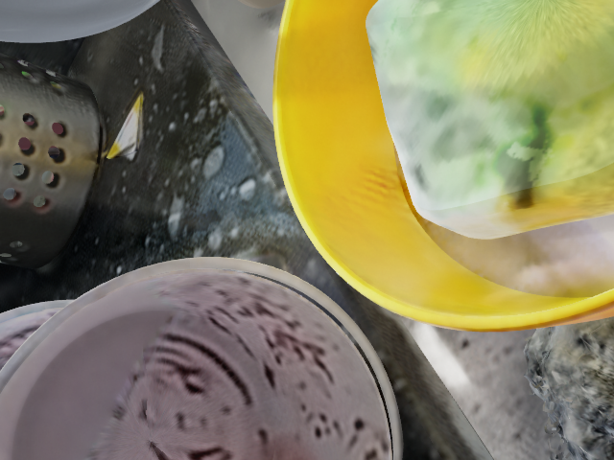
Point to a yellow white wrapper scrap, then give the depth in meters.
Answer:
(131, 134), 0.384 meters

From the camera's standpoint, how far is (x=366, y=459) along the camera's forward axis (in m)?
0.23

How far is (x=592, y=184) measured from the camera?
0.14 metres

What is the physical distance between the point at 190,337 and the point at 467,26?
5.22 inches

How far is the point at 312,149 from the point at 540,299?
2.75 inches

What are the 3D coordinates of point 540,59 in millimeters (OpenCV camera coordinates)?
(45, -33, 153)

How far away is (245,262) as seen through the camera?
203 mm

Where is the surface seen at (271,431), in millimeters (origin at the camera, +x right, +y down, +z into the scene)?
(-12, 67, 263)

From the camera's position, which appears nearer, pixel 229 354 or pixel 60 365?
pixel 60 365

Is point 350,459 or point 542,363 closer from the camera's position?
point 542,363

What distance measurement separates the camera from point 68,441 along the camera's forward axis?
235 mm

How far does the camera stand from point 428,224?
0.20 metres

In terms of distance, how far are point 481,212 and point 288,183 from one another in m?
0.05

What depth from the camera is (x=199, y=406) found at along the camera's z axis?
9.97 inches

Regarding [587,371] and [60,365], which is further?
[60,365]

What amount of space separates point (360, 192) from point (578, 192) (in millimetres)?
72

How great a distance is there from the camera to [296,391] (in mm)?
249

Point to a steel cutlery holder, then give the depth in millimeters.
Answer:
(61, 190), 394 millimeters

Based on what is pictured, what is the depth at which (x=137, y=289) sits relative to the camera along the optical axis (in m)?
0.20
